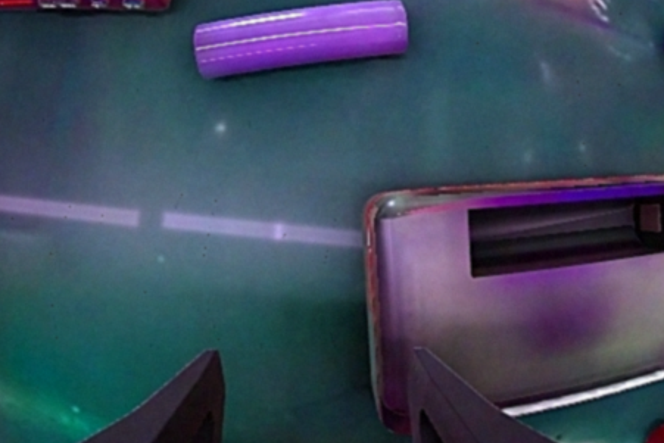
side-to-side offset of the loose battery located at (240, 49) from fingertips
Use centimetres. Roughly is fine.
2 centimetres to the left
Across and up/down, how far is the radio located at (549, 278) from where the TCP is pointing? Use centimetres. Roughly is fine.
7 centimetres to the right, then 1 centimetre up
What's the fingertip-to-target distance if the target is pixel (424, 165)? Use centimetres. Roughly is fine.
about 8 centimetres
Forward distance along the tool axis, fingertips to the loose battery located at (240, 49)? Use centimetres. Roughly is fine.
about 6 centimetres
Robot, how far are your fingertips from pixel (629, 430)? Use centimetres. Roughly is fine.
about 15 centimetres
